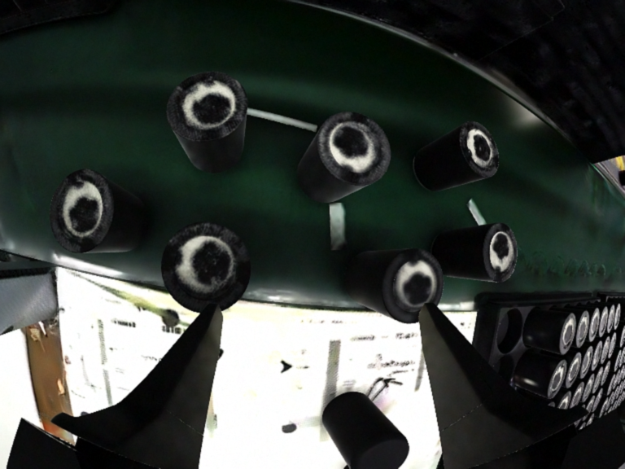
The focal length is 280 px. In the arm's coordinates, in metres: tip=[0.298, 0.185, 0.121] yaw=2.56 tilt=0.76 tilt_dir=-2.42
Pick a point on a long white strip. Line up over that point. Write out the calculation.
Long white strip: pixel (299, 123)
Going straight down, the gripper lands at: (274, 277)
Error right in the picture: about 0.024 m
Error up in the picture: about 0.167 m
Picture right, in the arm's axes = (cos(yaw), sin(yaw)) = (cos(2.56), sin(2.56)) = (-0.836, 0.549)
Picture up, in the arm's axes = (-sin(yaw), cos(yaw)) = (-0.549, -0.836)
Move = error right * picture right + error up * picture up = 0.024 * (-0.836, 0.549) + 0.167 * (-0.549, -0.836) = (-0.112, -0.126) m
New position = tip + move = (0.298, 0.185) + (-0.112, -0.126) = (0.186, 0.059) m
Distance to move = sqrt((-0.112)^2 + (-0.126)^2) = 0.169 m
Lined up before the move (within 0.02 m)? 0.169 >= 0.02, so no
